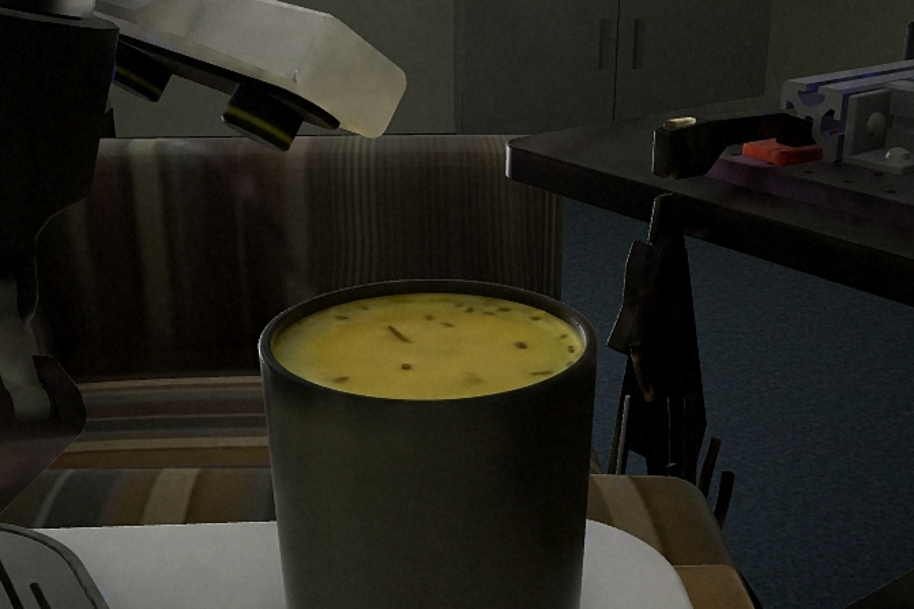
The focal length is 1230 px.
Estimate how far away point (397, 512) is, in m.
0.30
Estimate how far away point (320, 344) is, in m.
0.34
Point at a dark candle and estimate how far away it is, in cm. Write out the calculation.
Pixel: (466, 608)
Endpoints: (275, 500), (586, 500)
Size in the image = 586 - 275 = 311 px
Actual size ≈ 8.1 cm
Distance = focal length × actual size / size in the image = 1230 × 8.1 / 311 = 32.0 cm
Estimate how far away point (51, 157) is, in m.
0.29
